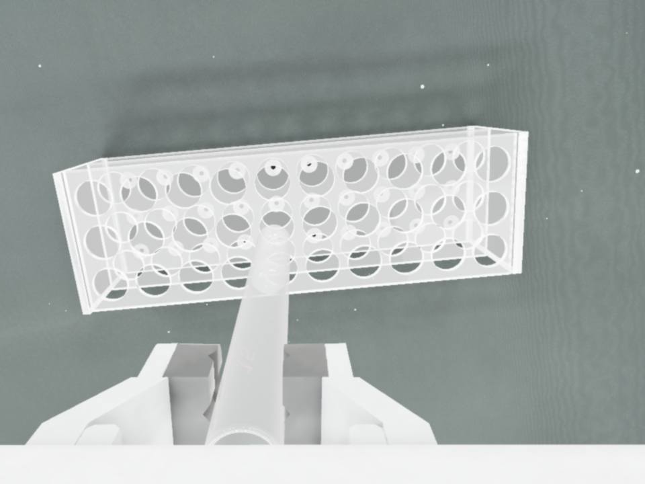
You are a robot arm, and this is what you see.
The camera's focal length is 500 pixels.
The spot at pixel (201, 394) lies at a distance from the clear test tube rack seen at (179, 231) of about 21.6 cm.
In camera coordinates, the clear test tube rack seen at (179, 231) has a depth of 30.4 cm.
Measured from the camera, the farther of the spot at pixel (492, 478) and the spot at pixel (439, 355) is the spot at pixel (439, 355).
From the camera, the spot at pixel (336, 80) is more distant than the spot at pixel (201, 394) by 22.4 cm.
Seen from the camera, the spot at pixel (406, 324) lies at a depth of 37.8 cm.
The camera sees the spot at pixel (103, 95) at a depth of 31.4 cm.
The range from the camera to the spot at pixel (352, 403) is 9.3 cm.
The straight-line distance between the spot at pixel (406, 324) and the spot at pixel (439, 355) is 3.9 cm.
